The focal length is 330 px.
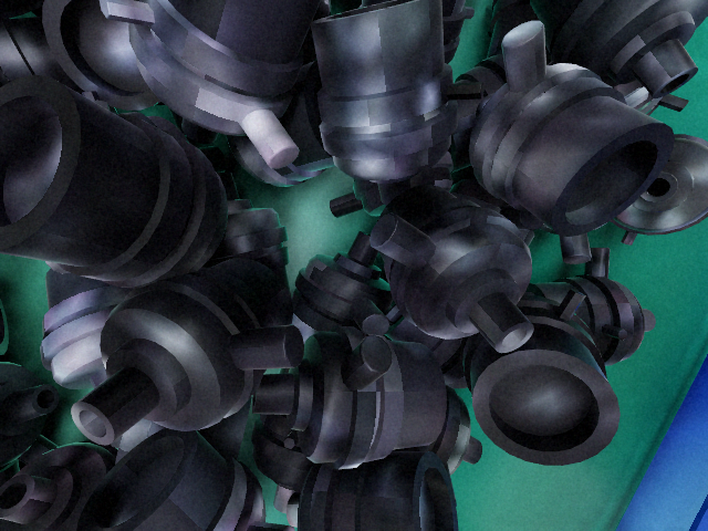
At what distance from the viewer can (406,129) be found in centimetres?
7.0

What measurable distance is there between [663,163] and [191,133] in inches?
4.31

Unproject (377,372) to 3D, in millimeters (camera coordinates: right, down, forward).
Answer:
(5, 20, 64)

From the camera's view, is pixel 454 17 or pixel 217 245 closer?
pixel 217 245

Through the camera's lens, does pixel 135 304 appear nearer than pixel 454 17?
Yes

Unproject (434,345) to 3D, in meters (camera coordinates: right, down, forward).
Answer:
(0.026, 0.026, 0.106)

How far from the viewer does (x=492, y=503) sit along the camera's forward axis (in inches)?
5.63

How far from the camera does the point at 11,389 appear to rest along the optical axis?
0.100 metres

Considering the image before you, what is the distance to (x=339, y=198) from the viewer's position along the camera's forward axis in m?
0.119

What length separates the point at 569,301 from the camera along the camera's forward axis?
0.254 feet

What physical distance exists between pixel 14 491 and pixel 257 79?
0.378ft

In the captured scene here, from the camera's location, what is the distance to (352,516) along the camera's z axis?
0.075 m

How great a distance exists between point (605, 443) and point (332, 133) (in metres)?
0.087

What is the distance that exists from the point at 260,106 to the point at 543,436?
0.315 feet

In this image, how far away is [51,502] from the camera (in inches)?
3.35

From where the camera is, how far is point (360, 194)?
10.9 centimetres

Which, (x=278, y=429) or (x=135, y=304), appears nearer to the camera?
(x=135, y=304)

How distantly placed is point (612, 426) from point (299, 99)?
100 millimetres

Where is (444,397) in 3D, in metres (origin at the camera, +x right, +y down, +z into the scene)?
(0.022, 0.033, 0.082)

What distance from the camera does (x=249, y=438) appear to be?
12.8 cm

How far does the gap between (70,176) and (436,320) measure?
0.070 m
